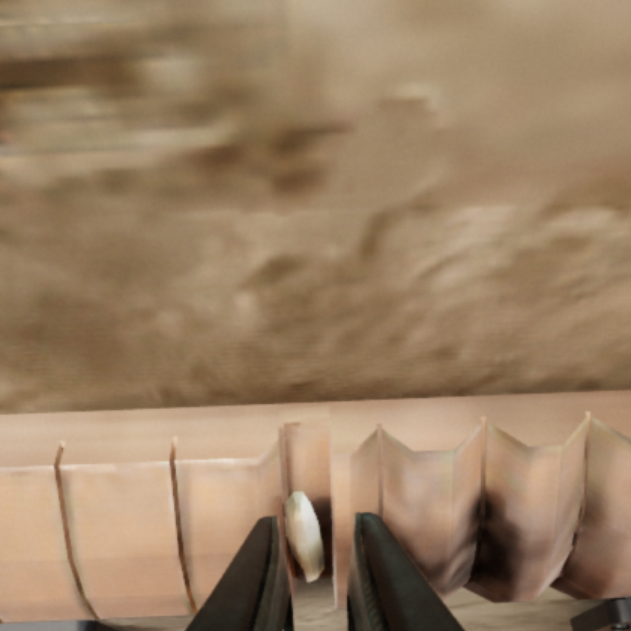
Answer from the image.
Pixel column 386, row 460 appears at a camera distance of 11 centimetres.
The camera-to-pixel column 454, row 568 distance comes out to 11 centimetres.
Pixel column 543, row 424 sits 11 centimetres from the camera.
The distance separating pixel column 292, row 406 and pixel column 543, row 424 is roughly 5 centimetres.
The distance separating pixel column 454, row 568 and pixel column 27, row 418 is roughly 9 centimetres.
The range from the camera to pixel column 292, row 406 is 11 centimetres.
